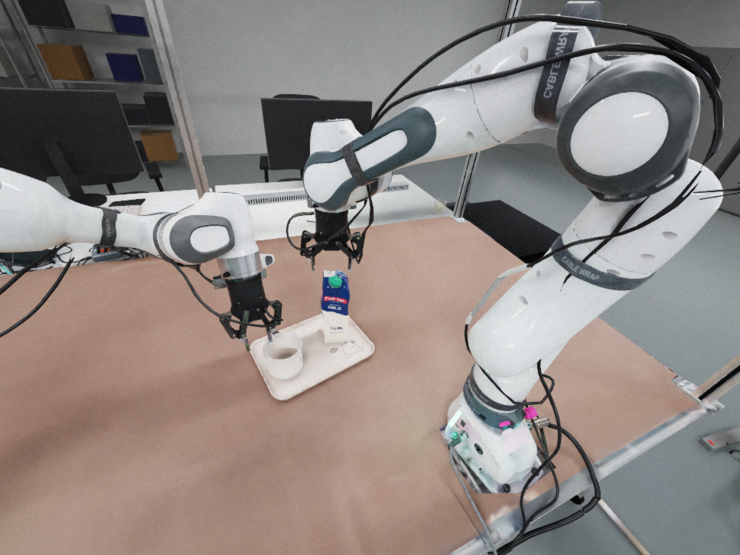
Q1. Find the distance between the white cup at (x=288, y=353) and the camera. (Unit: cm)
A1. 86.1 cm

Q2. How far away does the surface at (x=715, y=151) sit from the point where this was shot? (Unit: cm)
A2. 22.8 cm

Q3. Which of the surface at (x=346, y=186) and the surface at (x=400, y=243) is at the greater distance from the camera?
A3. the surface at (x=400, y=243)

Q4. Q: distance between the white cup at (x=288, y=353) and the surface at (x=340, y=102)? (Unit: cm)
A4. 141.0 cm

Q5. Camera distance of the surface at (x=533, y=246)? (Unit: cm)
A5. 161.2 cm

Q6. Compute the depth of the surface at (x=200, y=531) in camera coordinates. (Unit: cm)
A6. 54.8 cm

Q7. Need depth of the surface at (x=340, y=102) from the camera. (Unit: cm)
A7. 167.0 cm

